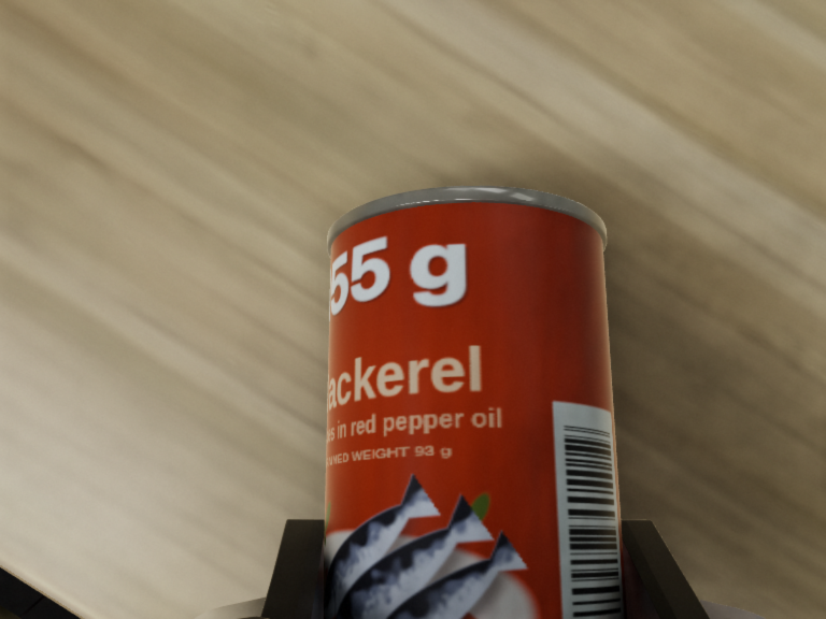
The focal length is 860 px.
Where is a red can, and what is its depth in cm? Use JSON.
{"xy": [497, 530], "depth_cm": 12.8}
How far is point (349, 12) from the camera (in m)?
0.193
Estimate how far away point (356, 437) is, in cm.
14.0
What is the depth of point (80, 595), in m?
0.193
